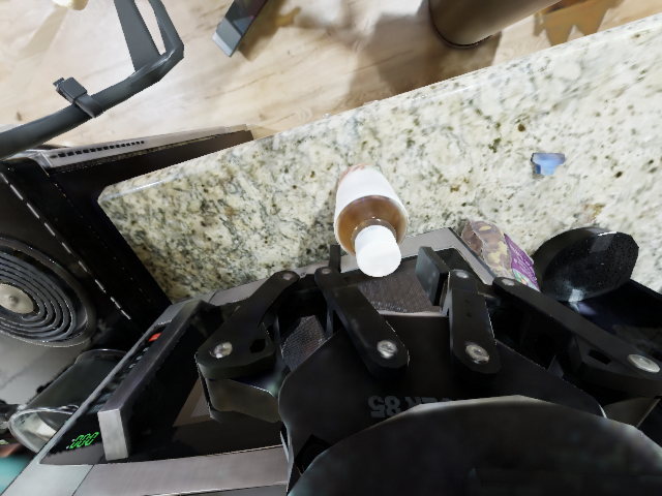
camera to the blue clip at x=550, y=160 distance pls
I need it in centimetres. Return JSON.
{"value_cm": 32.0}
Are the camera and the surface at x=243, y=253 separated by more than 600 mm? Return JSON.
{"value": false}
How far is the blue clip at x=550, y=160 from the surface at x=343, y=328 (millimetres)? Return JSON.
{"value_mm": 388}
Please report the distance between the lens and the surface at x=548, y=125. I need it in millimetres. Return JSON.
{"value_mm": 308}
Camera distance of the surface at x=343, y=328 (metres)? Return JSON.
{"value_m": 0.088}
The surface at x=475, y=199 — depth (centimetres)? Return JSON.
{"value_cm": 35.6}
